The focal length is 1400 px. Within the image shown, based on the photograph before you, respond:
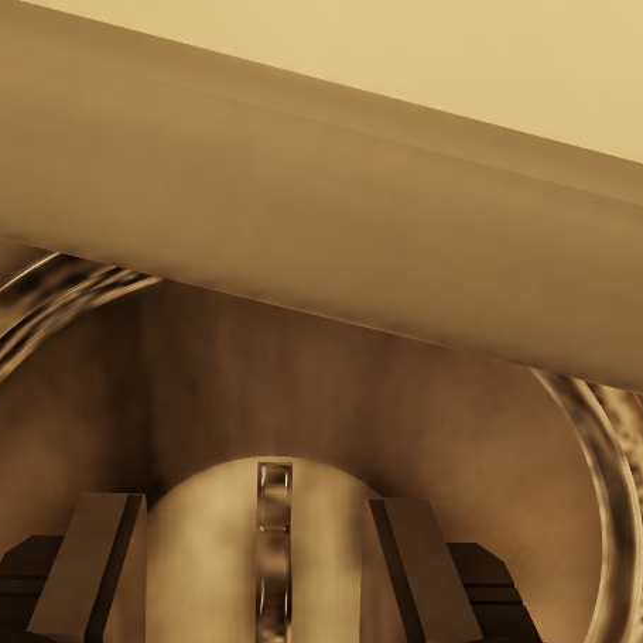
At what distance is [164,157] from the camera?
7.9 centimetres

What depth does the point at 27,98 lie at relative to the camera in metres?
0.077

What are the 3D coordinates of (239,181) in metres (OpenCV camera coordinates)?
(-0.005, -0.008, 0.079)

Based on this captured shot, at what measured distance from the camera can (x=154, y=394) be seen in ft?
0.522

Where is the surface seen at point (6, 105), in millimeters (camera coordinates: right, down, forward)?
(-18, -12, 77)

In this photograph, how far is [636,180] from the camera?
0.275ft

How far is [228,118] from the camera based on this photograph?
3.10 inches

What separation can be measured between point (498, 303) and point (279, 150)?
0.053ft

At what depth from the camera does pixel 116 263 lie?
8.3cm

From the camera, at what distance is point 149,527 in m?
0.164

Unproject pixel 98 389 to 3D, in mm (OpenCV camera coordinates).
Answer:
(-25, 8, 159)

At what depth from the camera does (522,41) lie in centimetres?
8.3

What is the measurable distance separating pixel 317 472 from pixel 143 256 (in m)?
0.084

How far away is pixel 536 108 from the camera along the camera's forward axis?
0.084 m
